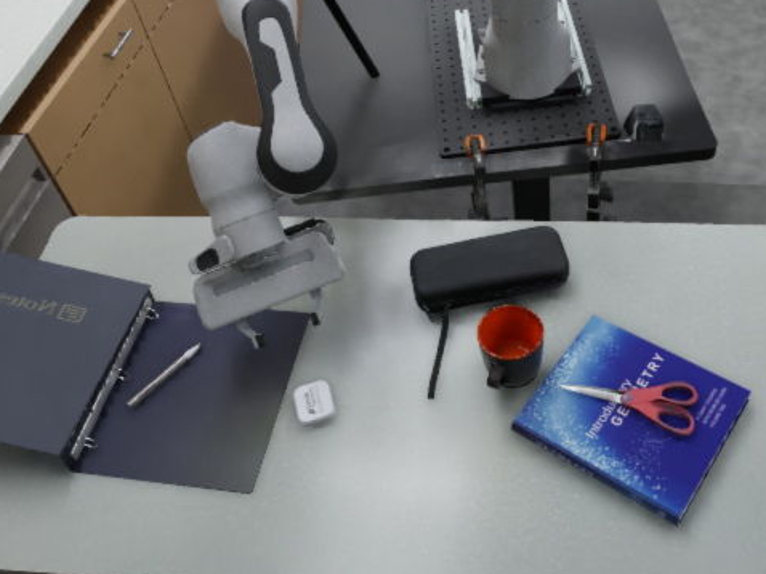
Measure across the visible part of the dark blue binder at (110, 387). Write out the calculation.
Real size ≈ 29.4 cm
Opposite edges: (93, 474), (132, 280)
Apparent size = √((132 − 93)² + (474 − 280)²) = 198 px
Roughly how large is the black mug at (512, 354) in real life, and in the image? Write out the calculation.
Real size ≈ 11.2 cm
Opposite edges: (508, 304), (515, 387)
Apparent size = √((515 − 508)² + (387 − 304)²) = 83 px
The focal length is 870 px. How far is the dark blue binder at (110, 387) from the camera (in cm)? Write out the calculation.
Distance from the camera = focal length × real size ÷ apparent size = 870 × 29.4 ÷ 198 = 129.2 cm
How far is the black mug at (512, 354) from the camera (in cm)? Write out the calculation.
Distance from the camera = focal length × real size ÷ apparent size = 870 × 11.2 ÷ 83 = 117.4 cm
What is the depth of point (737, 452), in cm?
108.4
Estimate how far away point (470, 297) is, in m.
1.25
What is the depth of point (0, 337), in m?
1.22
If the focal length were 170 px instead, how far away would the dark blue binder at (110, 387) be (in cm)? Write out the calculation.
Distance from the camera = focal length × real size ÷ apparent size = 170 × 29.4 ÷ 198 = 25.2 cm
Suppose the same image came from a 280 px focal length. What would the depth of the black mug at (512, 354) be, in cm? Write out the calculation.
Distance from the camera = focal length × real size ÷ apparent size = 280 × 11.2 ÷ 83 = 37.8 cm
